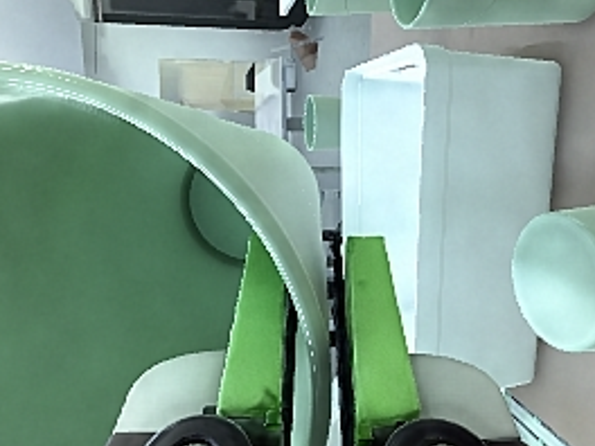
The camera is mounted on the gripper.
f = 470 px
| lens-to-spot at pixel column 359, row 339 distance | 0.061 m |
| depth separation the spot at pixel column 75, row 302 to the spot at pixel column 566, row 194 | 0.279 m |
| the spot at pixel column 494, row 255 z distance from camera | 0.435 m |
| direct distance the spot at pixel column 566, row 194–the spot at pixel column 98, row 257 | 0.412 m |
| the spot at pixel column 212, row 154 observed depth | 0.058 m |
